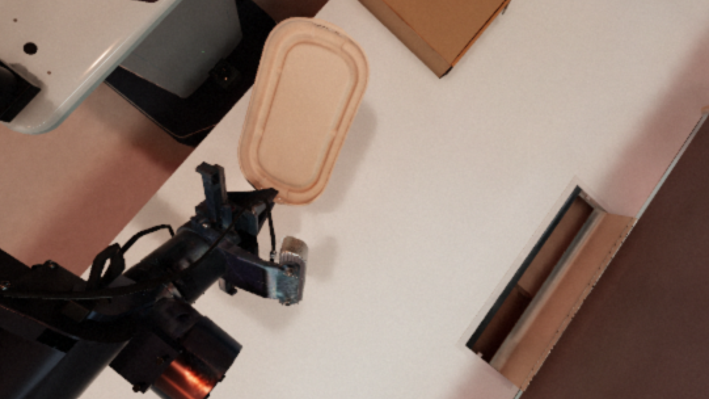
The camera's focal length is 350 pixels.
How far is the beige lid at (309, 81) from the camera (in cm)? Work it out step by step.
Physical span ≈ 19.9 cm
Edge pixels: (265, 188), (333, 23)
Span in pixels = √((333 − 265)² + (188 − 23)²) = 178 px
Distance = focal length × physical span / span in pixels = 350 × 19.9 / 178 = 39.1 cm
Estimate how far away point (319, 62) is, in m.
0.38
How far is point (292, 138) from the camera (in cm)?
40.0
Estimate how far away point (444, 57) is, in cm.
57.4
